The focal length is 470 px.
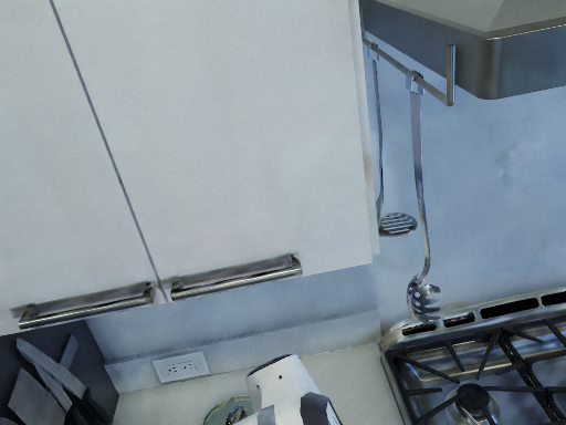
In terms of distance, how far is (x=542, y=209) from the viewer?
105.8cm

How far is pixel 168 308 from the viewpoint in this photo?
3.580 ft

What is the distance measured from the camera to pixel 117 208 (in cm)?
57.5

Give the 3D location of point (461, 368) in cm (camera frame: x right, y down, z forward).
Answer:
(38.8, 33.7, 102.0)

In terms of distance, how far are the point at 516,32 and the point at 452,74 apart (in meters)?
0.074

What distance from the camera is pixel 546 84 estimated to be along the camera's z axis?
1.334 feet

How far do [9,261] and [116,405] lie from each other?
702mm

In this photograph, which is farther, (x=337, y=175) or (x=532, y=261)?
(x=532, y=261)

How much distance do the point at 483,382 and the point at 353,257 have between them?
64.6cm

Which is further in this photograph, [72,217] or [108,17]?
[72,217]

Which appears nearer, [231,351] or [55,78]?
[55,78]

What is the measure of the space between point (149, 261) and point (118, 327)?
22.41 inches

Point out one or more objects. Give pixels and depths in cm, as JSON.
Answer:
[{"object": "cast iron stove grate", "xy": [530, 361], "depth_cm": 100.6}, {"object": "long knife", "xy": [62, 376], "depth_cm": 91.2}, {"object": "silver hanging utensil", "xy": [413, 227], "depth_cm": 88.1}, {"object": "wide cleaver knife", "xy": [46, 413], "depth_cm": 83.7}, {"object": "boning knife", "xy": [63, 403], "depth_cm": 89.8}]

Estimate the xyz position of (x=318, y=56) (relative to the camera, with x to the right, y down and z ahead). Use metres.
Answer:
(0.039, -0.168, 0.509)

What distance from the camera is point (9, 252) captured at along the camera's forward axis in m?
0.590

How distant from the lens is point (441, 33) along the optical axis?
468 mm

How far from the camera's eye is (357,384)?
108.5cm

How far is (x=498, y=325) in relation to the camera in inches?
43.96
